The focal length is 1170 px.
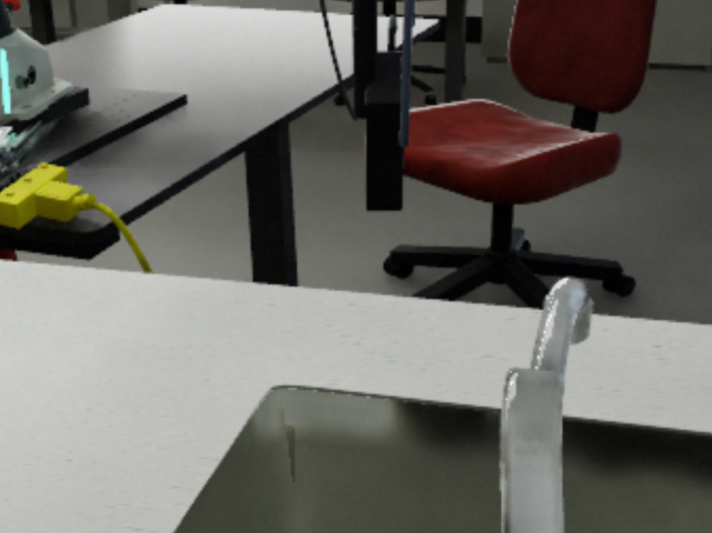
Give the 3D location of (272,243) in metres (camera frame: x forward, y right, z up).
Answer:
(2.399, -0.171, 0.047)

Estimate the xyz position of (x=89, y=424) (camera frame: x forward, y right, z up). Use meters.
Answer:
(0.711, -0.164, -0.097)

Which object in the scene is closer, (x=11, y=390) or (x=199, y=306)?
(x=11, y=390)

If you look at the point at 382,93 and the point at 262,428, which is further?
the point at 382,93

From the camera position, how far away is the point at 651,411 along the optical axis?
718 mm

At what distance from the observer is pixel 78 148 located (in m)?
1.457

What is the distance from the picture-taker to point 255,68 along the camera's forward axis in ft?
6.261

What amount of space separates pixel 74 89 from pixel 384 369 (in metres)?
0.933

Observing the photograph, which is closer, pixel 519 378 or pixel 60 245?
pixel 519 378

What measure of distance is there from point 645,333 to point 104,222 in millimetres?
649

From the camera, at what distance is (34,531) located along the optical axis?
0.607 metres

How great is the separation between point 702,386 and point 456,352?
160 mm

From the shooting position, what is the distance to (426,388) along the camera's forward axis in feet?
2.456

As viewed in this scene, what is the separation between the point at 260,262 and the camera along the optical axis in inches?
95.56

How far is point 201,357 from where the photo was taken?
79.4 cm

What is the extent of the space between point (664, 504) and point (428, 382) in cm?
16.3

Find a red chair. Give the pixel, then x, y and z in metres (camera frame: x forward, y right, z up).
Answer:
[546, 156], at (2.567, 0.413, 0.237)

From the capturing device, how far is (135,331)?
0.832 metres
